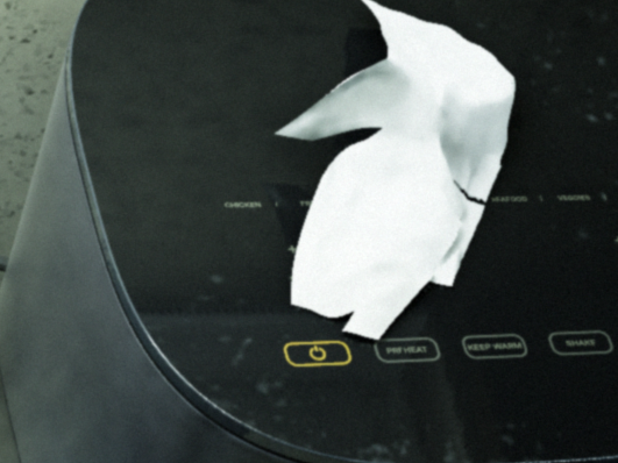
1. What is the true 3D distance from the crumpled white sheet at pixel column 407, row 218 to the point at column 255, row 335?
7.5 cm
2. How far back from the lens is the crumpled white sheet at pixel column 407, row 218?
110.3 cm
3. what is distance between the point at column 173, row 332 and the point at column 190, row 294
1.8 cm
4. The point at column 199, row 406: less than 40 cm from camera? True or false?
false
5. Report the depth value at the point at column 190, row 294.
107.2 cm
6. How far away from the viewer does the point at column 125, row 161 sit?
110.6 cm
